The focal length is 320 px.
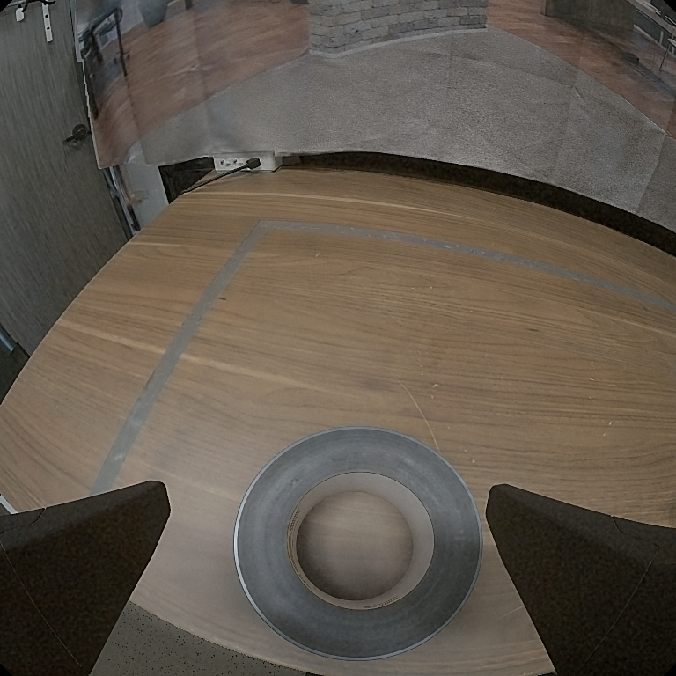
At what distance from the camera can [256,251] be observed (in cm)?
39.5

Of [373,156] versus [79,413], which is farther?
[373,156]

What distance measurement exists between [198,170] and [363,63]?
0.446 m

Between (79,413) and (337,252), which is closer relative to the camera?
(79,413)

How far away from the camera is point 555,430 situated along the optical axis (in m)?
0.236

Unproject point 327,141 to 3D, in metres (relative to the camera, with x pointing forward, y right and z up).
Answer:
(0.516, -0.018, 0.359)

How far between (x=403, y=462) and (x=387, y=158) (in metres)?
0.564

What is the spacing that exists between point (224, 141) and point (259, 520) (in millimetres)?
659

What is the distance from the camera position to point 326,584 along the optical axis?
169mm

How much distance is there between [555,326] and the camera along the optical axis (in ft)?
1.043

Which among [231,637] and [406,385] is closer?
[231,637]

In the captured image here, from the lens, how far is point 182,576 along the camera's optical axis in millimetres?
164

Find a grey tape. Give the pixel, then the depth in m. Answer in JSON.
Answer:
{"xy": [279, 572], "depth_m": 0.135}

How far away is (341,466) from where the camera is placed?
17.6cm

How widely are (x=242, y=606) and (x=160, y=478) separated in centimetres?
11.6

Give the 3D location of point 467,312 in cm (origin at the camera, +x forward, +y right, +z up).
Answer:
(32.8, 14.0, 2.8)

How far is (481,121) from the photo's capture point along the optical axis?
42.8 cm

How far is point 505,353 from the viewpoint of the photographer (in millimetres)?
293
